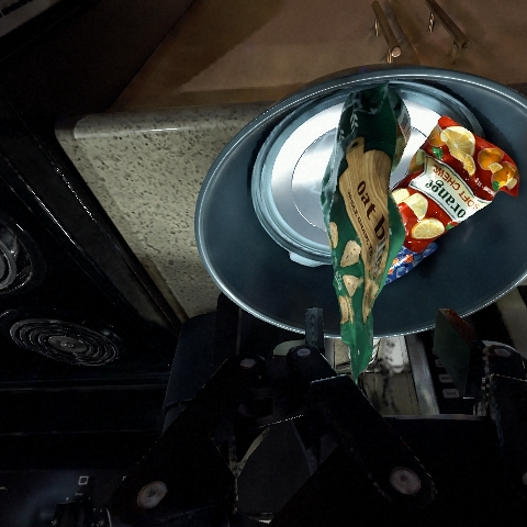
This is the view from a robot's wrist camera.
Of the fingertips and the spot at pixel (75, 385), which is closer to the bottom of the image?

The spot at pixel (75, 385).

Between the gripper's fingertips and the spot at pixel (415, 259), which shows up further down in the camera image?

The gripper's fingertips.

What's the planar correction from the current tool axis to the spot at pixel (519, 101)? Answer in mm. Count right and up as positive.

86, 107

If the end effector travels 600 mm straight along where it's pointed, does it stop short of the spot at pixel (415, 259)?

No.

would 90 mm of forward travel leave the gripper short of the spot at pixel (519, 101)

No.

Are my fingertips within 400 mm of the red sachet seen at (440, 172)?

Yes.

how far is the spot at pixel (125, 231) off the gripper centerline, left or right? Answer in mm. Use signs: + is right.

-272

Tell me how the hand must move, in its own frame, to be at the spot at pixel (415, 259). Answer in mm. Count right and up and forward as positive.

88, -37, 238

